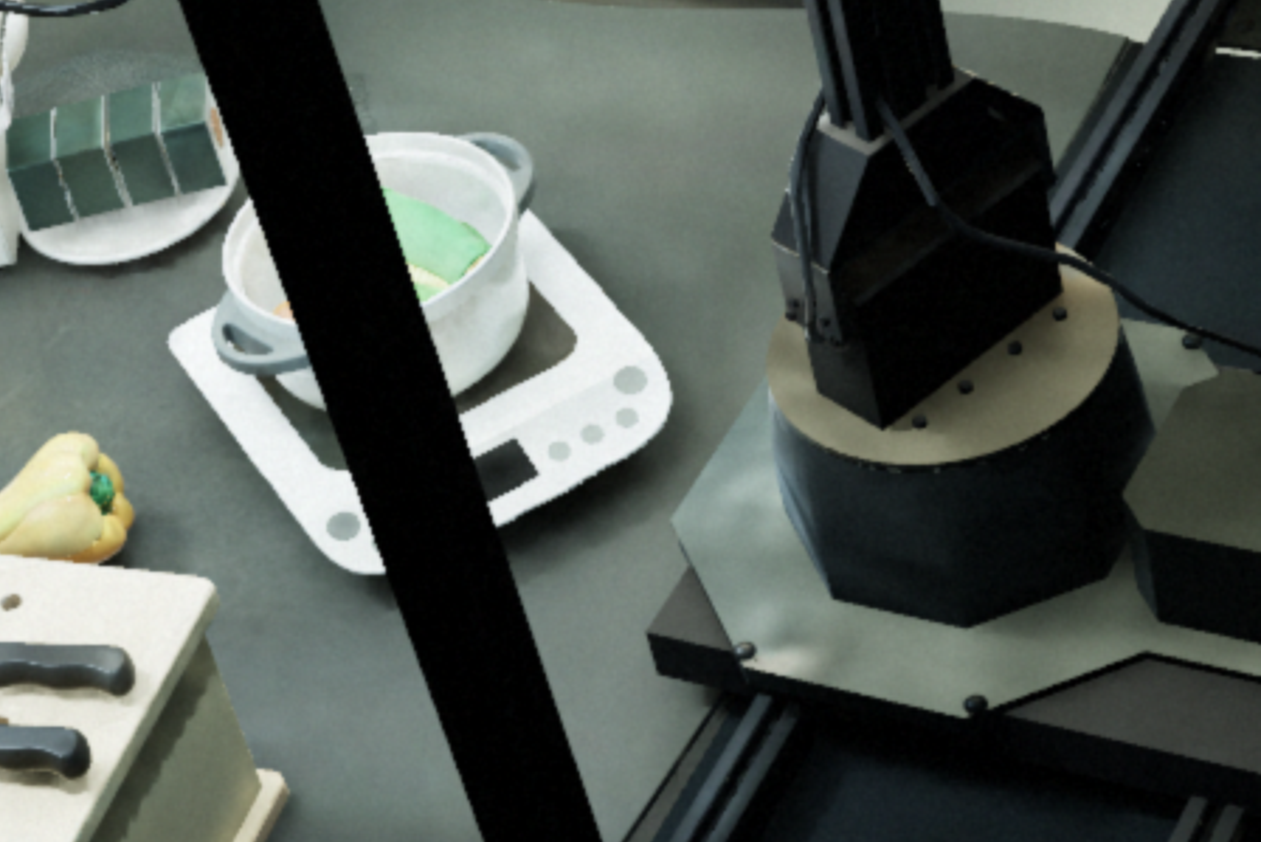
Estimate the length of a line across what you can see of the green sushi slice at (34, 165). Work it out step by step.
True span: about 5.0 cm
Edges: (24, 115), (48, 228)
Span in the image = sqrt((48 - 24)^2 + (228 - 115)^2) = 116 px
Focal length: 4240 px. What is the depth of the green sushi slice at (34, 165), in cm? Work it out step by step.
Depth = focal length * true span / span in the image = 4240 * 5.0 / 116 = 182.8 cm
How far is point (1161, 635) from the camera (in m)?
1.45
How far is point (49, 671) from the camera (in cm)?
145.5
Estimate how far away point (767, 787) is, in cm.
148.2
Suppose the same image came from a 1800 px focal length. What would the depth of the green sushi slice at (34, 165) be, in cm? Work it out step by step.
Depth = focal length * true span / span in the image = 1800 * 5.0 / 116 = 77.6 cm
